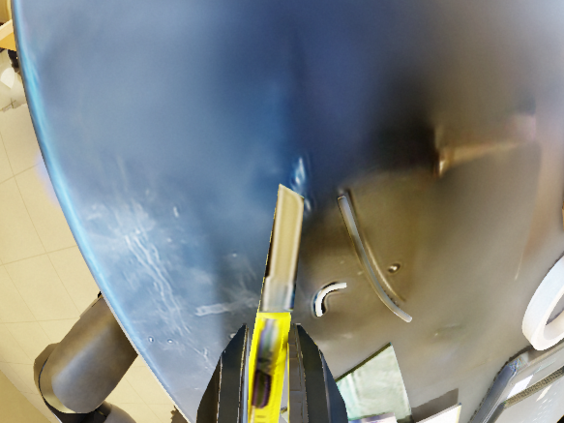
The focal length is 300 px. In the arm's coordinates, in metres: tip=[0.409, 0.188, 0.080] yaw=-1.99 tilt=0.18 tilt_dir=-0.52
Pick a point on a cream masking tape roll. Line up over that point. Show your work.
Cream masking tape roll: at (533, 315)
Going straight down, the gripper lands at: (267, 284)
Gap right in the image: about 0.211 m
Gap up in the image: about -0.039 m
Image right, in the arm's axes = (cos(yaw), sin(yaw)) = (cos(-1.99), sin(-1.99)) = (-0.407, -0.913)
Image up, in the arm's axes = (-sin(yaw), cos(yaw)) = (0.913, -0.407)
Move = gap right * image right + gap up * image up = 0.211 * (-0.407, -0.913) + (-0.039) * (0.913, -0.407) = (-0.121, -0.177) m
Target = tip + move = (0.409, 0.188) + (-0.121, -0.177) = (0.288, 0.011) m
Distance to move = sqrt((-0.121)^2 + (-0.177)^2) = 0.214 m
Already lined up (within 0.02 m)? 0.214 >= 0.02, so no
